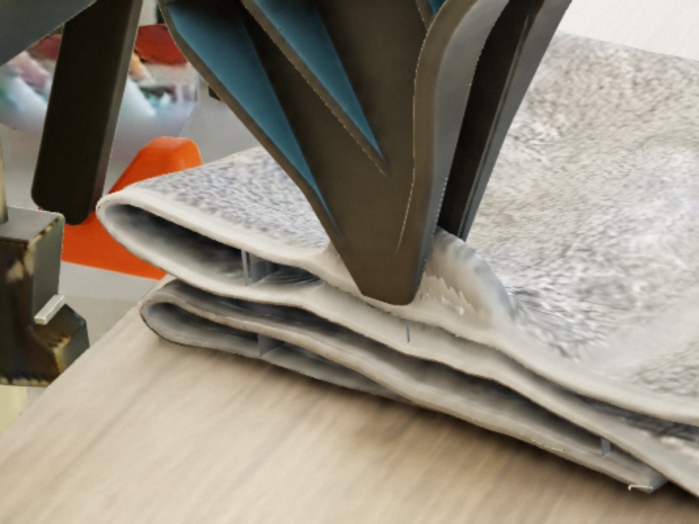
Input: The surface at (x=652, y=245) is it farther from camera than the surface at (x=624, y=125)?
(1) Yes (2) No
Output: (2)
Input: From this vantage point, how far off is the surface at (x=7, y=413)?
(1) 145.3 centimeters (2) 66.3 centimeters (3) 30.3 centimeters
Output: (2)
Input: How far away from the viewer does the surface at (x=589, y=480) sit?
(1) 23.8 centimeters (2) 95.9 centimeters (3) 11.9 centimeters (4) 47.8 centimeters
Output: (4)
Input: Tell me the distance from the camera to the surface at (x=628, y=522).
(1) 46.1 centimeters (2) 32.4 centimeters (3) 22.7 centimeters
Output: (1)
